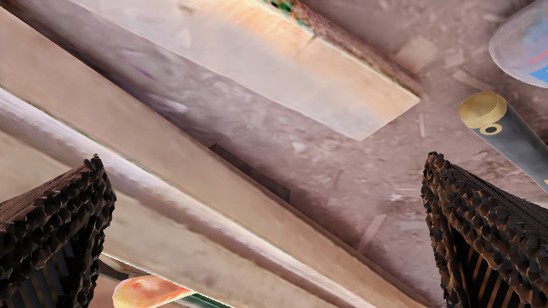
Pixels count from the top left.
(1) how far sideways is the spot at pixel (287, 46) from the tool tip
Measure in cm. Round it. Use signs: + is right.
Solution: 1
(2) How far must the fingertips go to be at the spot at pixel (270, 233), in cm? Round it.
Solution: 29
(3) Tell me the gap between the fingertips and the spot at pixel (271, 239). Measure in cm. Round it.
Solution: 29
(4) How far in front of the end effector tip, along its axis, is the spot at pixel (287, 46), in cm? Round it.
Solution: 17
